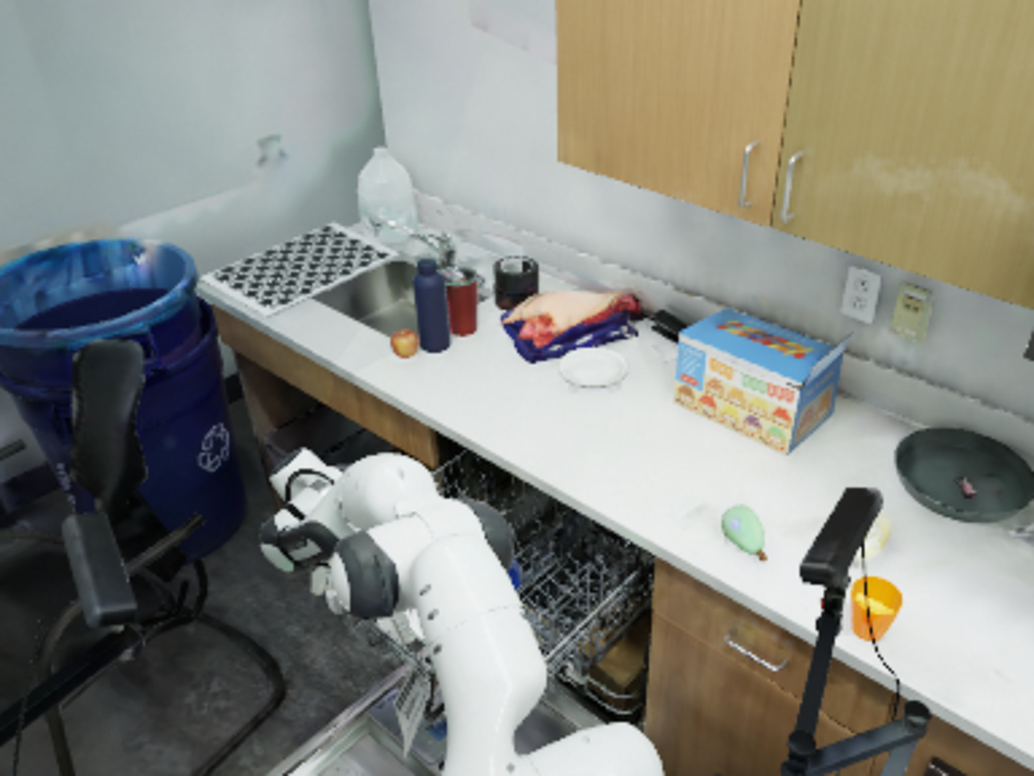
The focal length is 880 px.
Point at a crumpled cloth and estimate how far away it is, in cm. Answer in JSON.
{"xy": [572, 303], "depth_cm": 207.9}
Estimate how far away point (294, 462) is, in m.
1.399
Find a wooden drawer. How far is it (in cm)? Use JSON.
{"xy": [722, 626], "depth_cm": 153.8}
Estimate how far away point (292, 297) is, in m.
2.215
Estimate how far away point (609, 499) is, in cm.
162.3
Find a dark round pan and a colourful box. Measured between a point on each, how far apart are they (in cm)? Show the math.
Dark round pan: pixel (1000, 470), depth ≈ 171.1 cm
Colourful box: pixel (774, 367), depth ≈ 168.0 cm
Difference in the image plane ≈ 49.0 cm
Depth difference = 171.1 − 168.0 = 3.1 cm
Total distance = √(difference in the image plane² + depth difference²) = √(49.0² + 3.1²) = 49.1 cm
